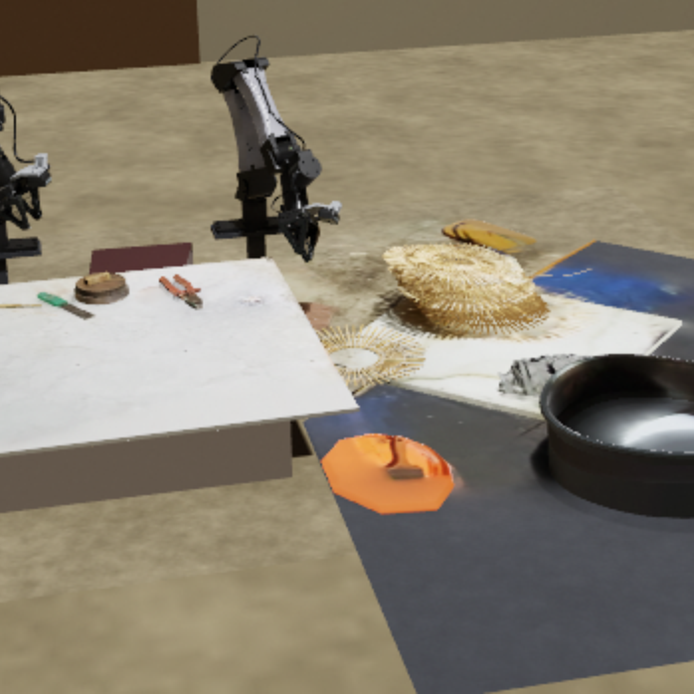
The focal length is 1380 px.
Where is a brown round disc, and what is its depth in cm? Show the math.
Location: (120, 291)
Opposite edges: (73, 288), (128, 288)
Span in pixels = 128 - 73 = 55 px
Real span ≈ 11.7 cm
Depth = focal length · real span / span in pixels = 1380 · 11.7 / 55 = 293.6 cm
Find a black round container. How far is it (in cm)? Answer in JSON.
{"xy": [607, 438], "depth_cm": 262.2}
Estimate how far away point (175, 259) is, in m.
3.47
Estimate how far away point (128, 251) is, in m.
3.53
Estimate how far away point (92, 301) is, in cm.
292.8
